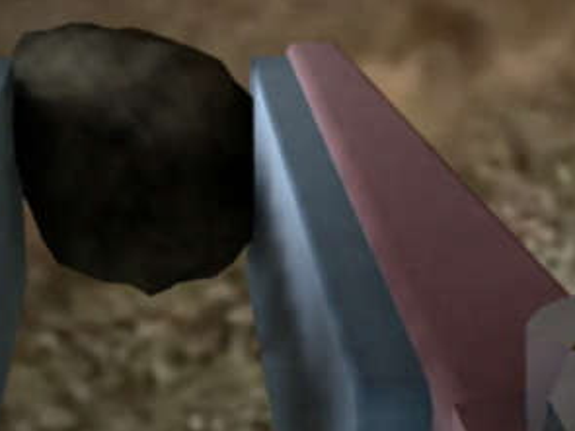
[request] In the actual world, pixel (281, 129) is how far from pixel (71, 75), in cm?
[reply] 1.9 cm
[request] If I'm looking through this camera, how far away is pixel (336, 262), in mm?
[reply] 69 mm
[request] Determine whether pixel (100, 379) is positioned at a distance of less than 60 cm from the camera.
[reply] yes
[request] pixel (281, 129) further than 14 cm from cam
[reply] no
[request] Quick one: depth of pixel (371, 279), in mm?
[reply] 67 mm
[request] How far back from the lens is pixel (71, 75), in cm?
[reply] 10.2 cm
